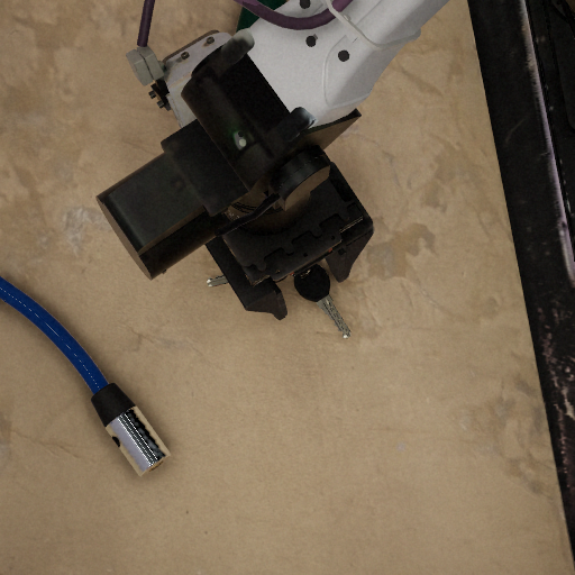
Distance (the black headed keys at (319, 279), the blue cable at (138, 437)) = 0.16 m
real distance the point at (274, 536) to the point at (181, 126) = 0.27 m
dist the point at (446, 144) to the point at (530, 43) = 0.09 m
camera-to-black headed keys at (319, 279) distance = 1.40 m
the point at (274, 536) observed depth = 1.38 m
